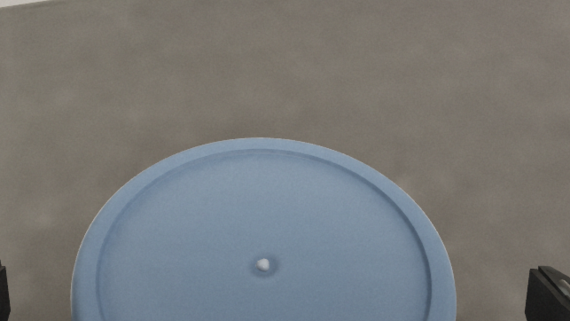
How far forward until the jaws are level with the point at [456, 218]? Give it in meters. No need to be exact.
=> About 0.17 m.
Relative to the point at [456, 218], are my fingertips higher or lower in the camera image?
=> Lower.
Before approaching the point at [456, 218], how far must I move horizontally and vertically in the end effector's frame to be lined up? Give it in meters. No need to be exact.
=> 0.08 m right, then 0.07 m down.
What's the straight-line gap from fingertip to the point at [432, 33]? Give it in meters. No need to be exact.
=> About 0.31 m.
